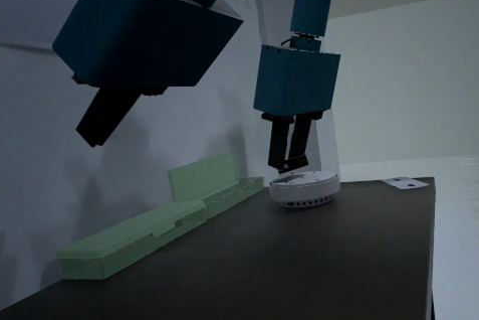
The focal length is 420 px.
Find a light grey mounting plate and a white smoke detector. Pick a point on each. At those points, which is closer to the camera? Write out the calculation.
Light grey mounting plate: pixel (406, 182), depth ≈ 63.0 cm
White smoke detector: pixel (298, 193), depth ≈ 55.3 cm
Compare the depths: 55.3 < 63.0
Closer to the camera: white smoke detector
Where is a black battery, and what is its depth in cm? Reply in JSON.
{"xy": [295, 160], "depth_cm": 59.4}
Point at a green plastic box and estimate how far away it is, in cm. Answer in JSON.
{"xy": [224, 179], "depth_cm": 71.6}
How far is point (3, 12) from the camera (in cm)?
37.5
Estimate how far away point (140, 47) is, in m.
0.300
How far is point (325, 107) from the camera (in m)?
0.619
